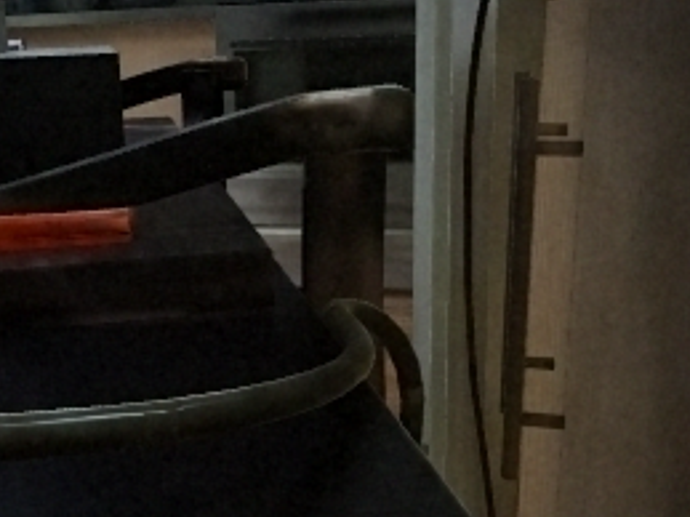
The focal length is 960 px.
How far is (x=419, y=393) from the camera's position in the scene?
20.6 cm

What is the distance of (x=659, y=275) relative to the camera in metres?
0.29

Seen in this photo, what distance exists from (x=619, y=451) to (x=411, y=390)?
0.17 meters

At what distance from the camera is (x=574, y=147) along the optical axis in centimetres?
48.2

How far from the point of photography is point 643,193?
0.33m

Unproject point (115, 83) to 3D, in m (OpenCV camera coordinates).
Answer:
(-0.064, -0.049, 0.264)

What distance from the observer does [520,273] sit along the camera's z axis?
0.50 metres

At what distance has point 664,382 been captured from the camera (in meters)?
0.28

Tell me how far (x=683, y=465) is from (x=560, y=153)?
10.11 inches

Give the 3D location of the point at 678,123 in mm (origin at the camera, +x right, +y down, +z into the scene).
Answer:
(90, -37, 275)

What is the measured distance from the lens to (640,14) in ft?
1.15

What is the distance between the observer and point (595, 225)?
0.45m

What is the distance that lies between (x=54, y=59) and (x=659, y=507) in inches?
8.19

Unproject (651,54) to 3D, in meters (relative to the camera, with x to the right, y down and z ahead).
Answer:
(0.097, -0.065, 0.323)

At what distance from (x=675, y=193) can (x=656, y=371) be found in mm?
53

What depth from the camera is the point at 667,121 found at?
0.955ft

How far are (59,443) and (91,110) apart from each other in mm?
177
